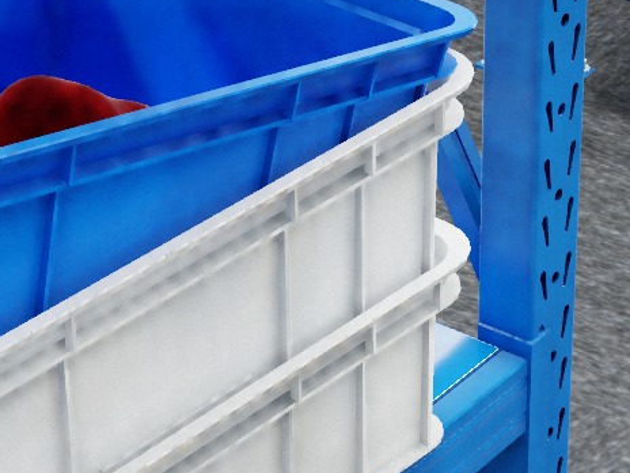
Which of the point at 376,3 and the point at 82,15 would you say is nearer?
the point at 376,3

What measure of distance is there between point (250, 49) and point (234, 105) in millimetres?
248

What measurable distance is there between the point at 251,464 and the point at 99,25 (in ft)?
1.12

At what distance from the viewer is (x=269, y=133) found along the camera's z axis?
1326 millimetres

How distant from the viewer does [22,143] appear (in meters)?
1.16

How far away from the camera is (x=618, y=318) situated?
2.18 m

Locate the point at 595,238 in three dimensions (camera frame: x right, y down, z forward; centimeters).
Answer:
(25.9, 0.2, 229.4)

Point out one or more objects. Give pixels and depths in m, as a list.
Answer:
- white bin (371,408): 1.490 m

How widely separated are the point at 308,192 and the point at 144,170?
130 mm

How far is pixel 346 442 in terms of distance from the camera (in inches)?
58.36

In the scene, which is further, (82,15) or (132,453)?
(82,15)

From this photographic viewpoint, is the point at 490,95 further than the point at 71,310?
Yes

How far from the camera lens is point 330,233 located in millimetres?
1396

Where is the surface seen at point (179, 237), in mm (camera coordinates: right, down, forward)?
(-70, 0, 1278)

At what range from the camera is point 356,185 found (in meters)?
1.38

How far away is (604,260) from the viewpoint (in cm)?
226.1

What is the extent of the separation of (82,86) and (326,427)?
0.25 m

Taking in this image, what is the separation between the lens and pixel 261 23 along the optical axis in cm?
151.3
